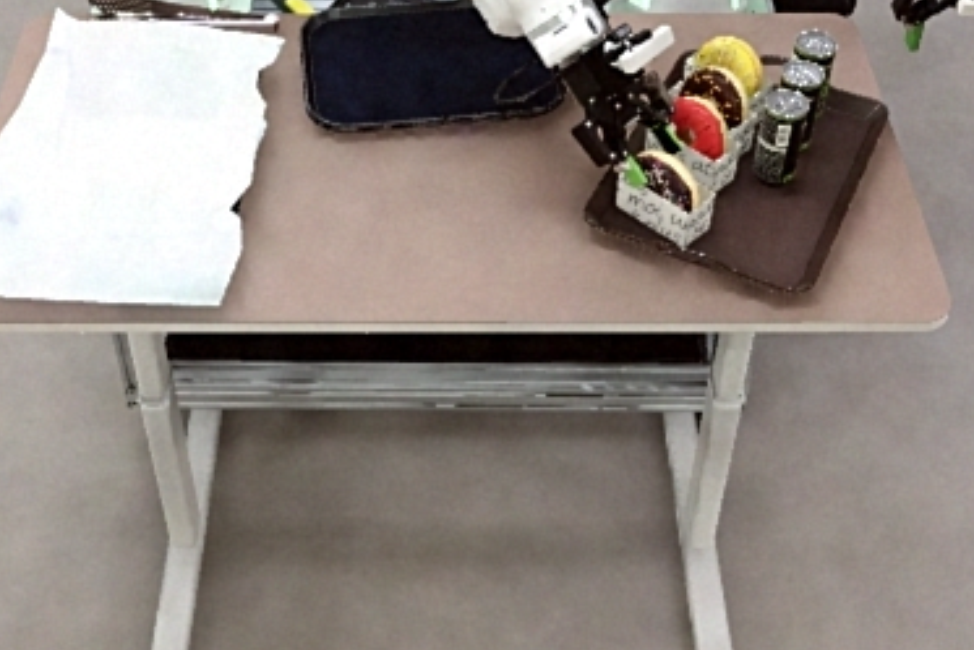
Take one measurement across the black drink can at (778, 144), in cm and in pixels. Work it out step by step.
Physical span ≈ 12.6 cm
Edges: (771, 187), (789, 88)
Span in pixels = √((789 − 771)² + (187 − 88)²) = 101 px
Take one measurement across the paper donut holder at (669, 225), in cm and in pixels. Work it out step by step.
Physical span ≈ 12.0 cm
Edges: (616, 204), (710, 216)
Span in pixels = √((710 − 616)² + (216 − 204)²) = 95 px
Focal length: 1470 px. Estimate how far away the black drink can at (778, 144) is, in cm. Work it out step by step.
Depth = focal length × physical span / span in pixels = 1470 × 12.6 / 101 = 183.4 cm
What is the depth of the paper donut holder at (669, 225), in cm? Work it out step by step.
Depth = focal length × physical span / span in pixels = 1470 × 12.0 / 95 = 185.7 cm
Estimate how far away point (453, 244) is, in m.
1.778
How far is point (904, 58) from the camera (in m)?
3.506
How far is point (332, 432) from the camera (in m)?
2.684
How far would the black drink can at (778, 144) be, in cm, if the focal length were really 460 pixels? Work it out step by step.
Depth = focal length × physical span / span in pixels = 460 × 12.6 / 101 = 57.4 cm
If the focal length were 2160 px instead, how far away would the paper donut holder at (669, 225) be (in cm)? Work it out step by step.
Depth = focal length × physical span / span in pixels = 2160 × 12.0 / 95 = 272.8 cm
